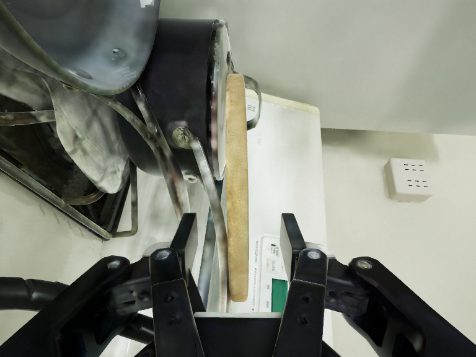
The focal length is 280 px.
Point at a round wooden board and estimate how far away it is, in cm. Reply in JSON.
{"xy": [237, 124], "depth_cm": 16.0}
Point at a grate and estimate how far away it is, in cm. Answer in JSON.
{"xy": [15, 172], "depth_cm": 19.4}
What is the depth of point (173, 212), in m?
0.428
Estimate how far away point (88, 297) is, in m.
0.096
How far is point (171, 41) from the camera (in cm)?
23.6
